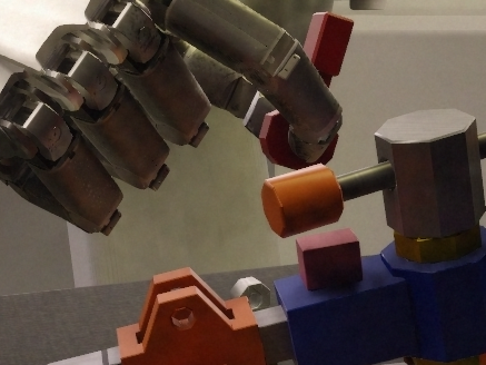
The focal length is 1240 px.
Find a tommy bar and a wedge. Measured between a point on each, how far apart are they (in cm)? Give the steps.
Tommy bar: pixel (324, 199), depth ≈ 36.5 cm
Wedge: pixel (327, 254), depth ≈ 38.2 cm
Gap in the image plane ≈ 1.6 cm
Depth gap = 38.2 − 36.5 = 1.7 cm
Distance = √(gap in the image plane² + depth gap²) = √(1.6² + 1.7²) = 2.3 cm
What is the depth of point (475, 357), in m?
0.391
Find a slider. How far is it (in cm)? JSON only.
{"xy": [206, 354], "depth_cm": 38.7}
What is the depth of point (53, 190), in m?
0.427
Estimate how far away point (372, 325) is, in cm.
38.6
